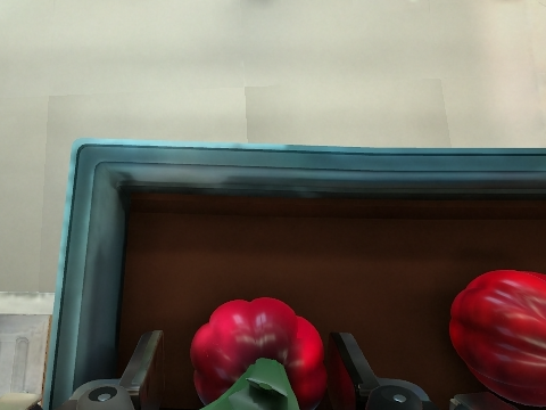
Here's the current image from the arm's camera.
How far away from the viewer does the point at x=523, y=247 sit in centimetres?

19.7 centimetres

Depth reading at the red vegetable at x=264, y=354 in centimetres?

14.1 centimetres

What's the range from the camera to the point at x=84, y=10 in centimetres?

99.4 centimetres

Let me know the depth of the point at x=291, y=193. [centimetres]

18.6 centimetres

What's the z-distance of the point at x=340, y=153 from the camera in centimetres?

16.6 centimetres

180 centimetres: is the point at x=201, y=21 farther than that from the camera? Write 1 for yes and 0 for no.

0

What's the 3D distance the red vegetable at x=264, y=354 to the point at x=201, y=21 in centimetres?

97.7 centimetres

